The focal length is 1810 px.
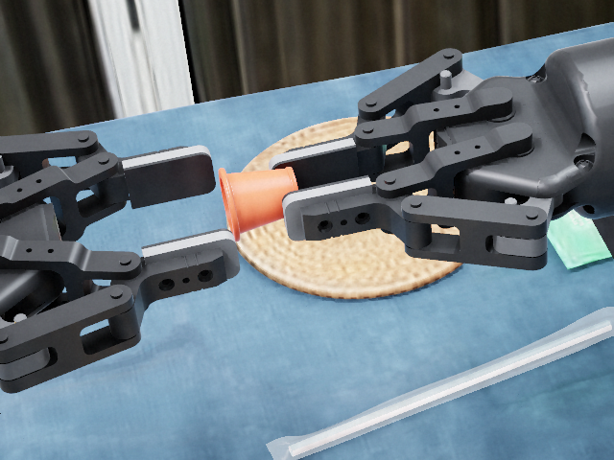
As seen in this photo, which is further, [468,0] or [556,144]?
[468,0]

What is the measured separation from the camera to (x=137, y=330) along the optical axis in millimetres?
717

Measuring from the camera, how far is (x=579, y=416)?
0.910 metres

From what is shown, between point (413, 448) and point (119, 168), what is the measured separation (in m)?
0.230

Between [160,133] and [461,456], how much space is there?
1.064 feet

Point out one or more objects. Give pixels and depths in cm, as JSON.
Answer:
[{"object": "plastic wrapped straw", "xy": [499, 368], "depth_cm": 93.2}]

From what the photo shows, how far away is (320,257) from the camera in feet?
3.307

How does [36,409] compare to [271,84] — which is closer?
[36,409]

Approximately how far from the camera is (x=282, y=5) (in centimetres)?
122.3

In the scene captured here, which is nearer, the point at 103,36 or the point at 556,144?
the point at 556,144

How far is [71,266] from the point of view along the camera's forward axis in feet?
2.360

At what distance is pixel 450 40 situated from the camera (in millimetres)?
1318

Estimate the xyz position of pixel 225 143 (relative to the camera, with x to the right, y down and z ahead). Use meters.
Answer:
(-0.049, -0.053, 1.104)

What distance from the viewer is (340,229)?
75.1 cm

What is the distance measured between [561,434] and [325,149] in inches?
8.82

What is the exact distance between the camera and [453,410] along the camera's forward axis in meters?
0.921

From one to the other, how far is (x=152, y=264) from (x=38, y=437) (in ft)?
0.787

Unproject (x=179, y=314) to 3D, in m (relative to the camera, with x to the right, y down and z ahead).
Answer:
(-0.070, 0.047, 0.993)
